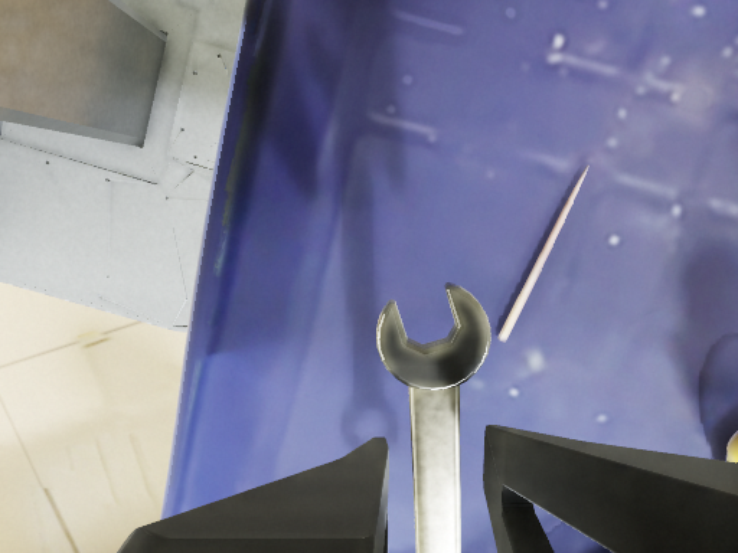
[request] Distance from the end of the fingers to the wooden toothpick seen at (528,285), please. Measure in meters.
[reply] 0.066 m.
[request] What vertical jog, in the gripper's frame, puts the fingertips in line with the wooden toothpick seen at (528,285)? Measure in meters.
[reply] Up: 0.029 m.
